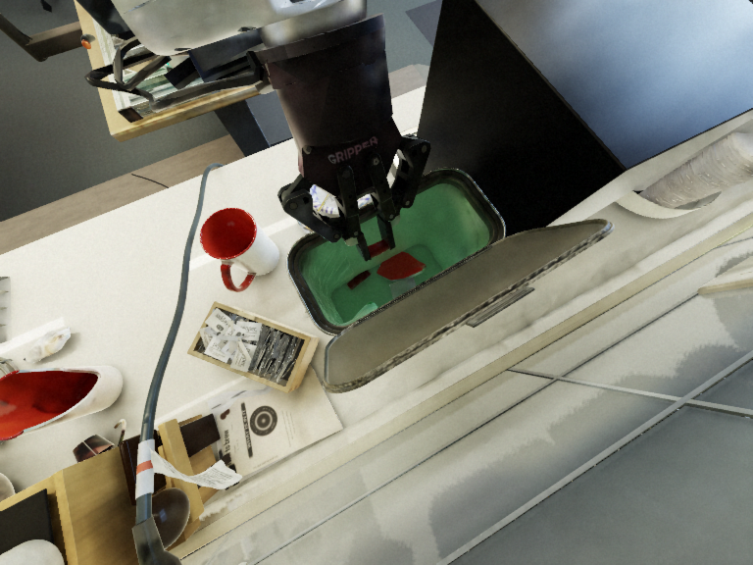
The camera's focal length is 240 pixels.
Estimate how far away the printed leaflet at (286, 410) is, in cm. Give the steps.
Real size: about 19.6 cm
Opposite edges: (216, 445), (325, 391)
Apparent size = sqrt((325 - 216)^2 + (445 - 391)^2) = 122 px
Distance from the camera = focal length * real size / apparent size = 240 * 19.6 / 122 = 38.6 cm
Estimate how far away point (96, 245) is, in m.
0.495
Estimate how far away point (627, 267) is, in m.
0.486
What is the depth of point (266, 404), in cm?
41.5
